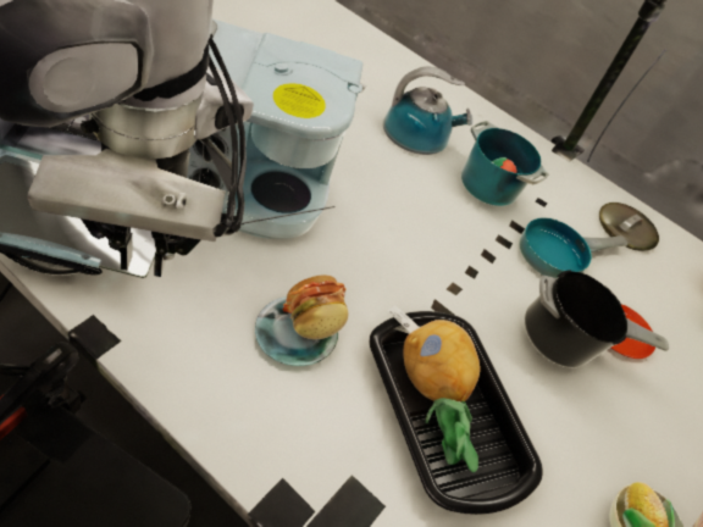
Q: What's the as-the-crow-flies distance from the teal kettle located at [431, 127] to the black pot located at [564, 323]? In millimetres, please.
A: 422 millimeters
Q: Given the toy hamburger located at [308, 304] and the teal kettle located at [431, 127], return the one farther from the camera.
A: the teal kettle
Q: Camera-to-black pot located at [564, 323] range? In millimetres, please.
A: 775 millimeters
Q: What distance is the small teal pan located at [569, 250] from the camera at? In millimetres, please.
A: 994 millimeters
Q: As seen in the photo, which lies farther from the camera: the spot at [612, 499] or the spot at [317, 222]?
A: the spot at [317, 222]
Q: Where along the depth axis is the orange plush pineapple located at [433, 345], counting from the camera? In millimetres, please.
A: 710 millimeters
Q: How far away from the viewer does the spot at [183, 310] sit? In millimetres, please.
A: 738 millimeters
